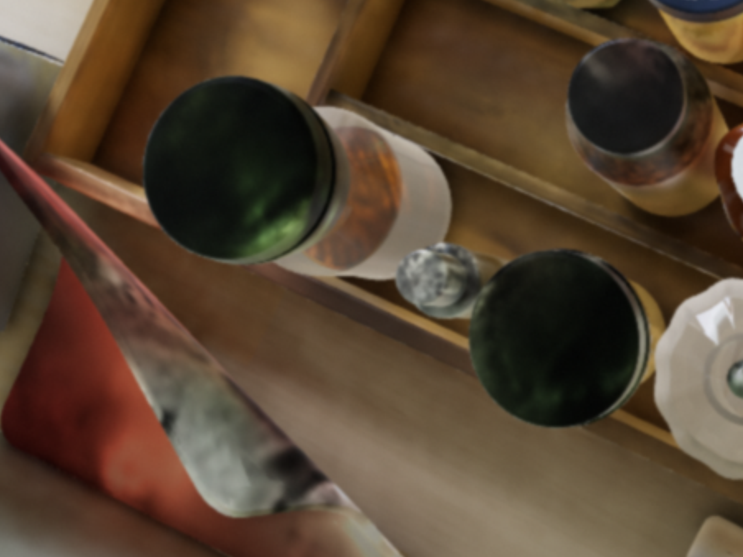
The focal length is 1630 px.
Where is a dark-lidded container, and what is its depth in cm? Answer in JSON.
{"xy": [530, 334], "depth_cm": 47.6}
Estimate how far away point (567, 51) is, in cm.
62.6
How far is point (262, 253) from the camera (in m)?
0.456
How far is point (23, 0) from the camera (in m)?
0.684
